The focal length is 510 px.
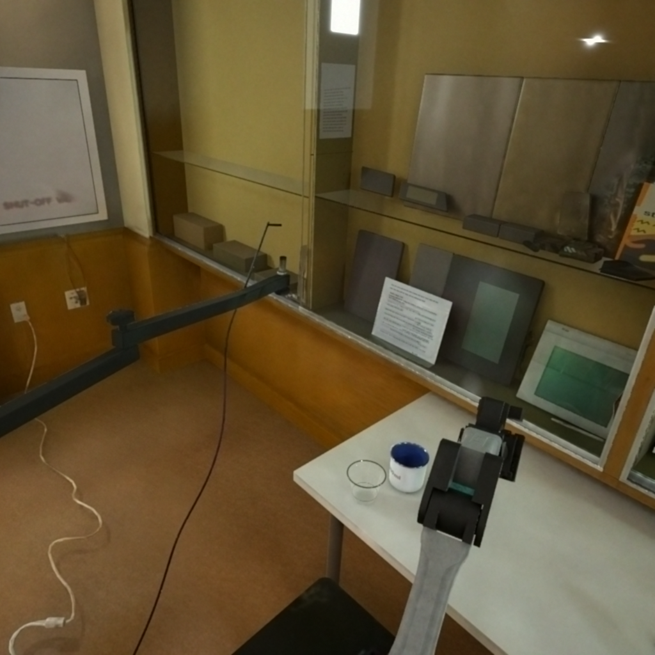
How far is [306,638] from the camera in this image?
0.866m

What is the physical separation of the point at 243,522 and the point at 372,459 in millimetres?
1010

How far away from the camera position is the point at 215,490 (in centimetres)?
230.2

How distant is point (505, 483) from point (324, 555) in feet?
3.192

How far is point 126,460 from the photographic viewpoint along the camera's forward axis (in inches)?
96.43

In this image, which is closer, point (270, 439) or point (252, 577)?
point (252, 577)

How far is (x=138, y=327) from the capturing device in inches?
24.71

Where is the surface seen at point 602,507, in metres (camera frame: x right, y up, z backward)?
(0.687, -0.450, -1.266)

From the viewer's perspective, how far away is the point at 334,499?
49.17 inches

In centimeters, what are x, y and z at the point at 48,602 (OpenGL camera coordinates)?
(-98.5, -97.1, -178.9)

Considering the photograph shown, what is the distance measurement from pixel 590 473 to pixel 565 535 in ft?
0.580

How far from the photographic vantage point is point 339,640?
0.866 meters

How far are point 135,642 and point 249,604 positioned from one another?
0.383 meters

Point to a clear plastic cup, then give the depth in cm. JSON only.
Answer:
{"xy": [370, 484], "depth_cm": 127.7}

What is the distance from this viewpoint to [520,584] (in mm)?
1062

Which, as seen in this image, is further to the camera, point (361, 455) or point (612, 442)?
point (361, 455)

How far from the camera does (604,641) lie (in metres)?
0.960

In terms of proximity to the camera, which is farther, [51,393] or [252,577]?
[252,577]
